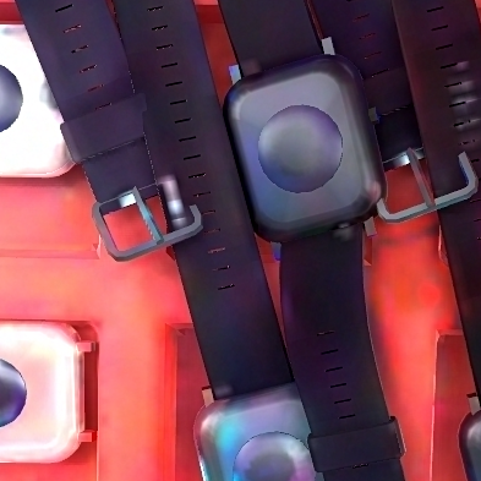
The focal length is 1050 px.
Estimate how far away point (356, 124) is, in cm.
25.9
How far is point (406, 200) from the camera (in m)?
0.270
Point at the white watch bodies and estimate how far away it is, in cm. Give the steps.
Pixel: (7, 380)
Edges: (1, 320), (1, 462)
Apparent size = 462 - 320 = 142 px
Real size: about 3.8 cm
Distance = focal length * real size / apparent size = 1050 * 3.8 / 142 = 28.1 cm
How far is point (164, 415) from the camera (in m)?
0.279
